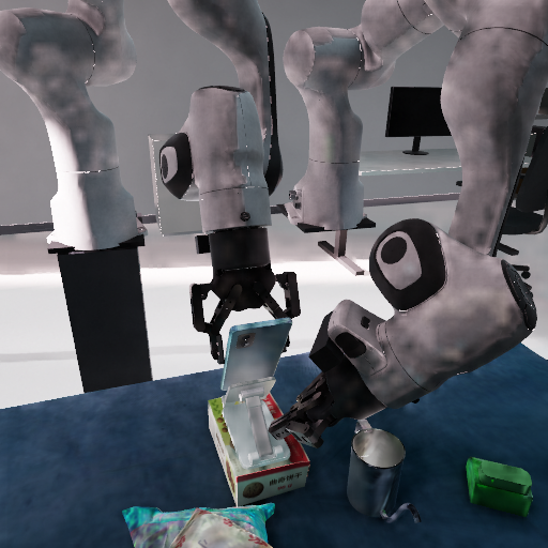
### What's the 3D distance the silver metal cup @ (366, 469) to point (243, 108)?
451 mm

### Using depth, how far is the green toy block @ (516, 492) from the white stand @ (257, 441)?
327 mm

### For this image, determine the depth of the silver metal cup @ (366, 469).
519 mm

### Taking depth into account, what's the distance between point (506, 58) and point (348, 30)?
461 mm

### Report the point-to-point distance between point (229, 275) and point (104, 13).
482 mm

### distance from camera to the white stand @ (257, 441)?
555 mm

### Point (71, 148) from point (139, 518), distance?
588 mm

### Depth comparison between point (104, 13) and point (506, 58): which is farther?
Point (104, 13)

